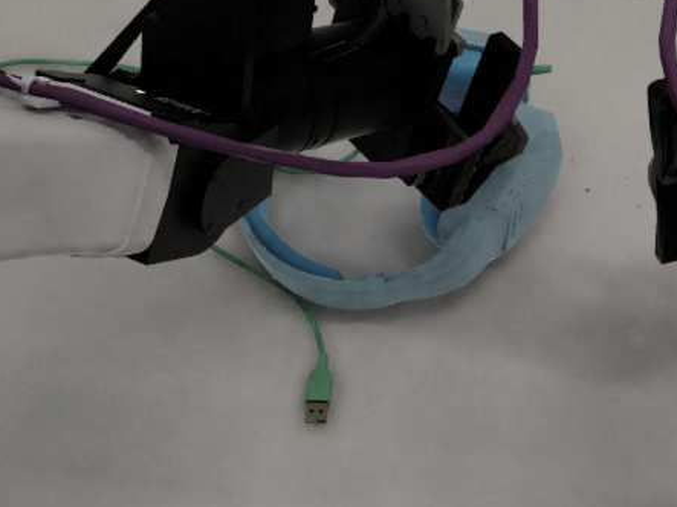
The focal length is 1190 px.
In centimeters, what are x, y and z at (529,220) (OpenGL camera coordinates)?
(12.0, 2.1, -74.9)

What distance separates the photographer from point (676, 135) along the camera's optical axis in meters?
0.55

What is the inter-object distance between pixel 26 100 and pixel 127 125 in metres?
0.04

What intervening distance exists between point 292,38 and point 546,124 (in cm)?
24.5

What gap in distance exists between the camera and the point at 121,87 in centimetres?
49.9

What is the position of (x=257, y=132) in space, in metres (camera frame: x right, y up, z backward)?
(-0.033, 0.051, -0.507)

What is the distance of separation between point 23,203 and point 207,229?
10.2 cm

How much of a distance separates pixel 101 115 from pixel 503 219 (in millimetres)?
349

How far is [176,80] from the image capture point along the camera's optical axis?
0.52 metres

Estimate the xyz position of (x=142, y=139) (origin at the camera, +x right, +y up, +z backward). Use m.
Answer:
(-0.069, 0.041, -0.443)

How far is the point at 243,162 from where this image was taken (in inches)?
19.61

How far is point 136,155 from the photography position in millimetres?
442

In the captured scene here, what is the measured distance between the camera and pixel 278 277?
74.7cm

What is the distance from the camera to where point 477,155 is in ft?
1.98

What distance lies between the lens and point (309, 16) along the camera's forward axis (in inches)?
20.89

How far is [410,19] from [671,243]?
0.17 meters

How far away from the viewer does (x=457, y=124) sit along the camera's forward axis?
0.60m
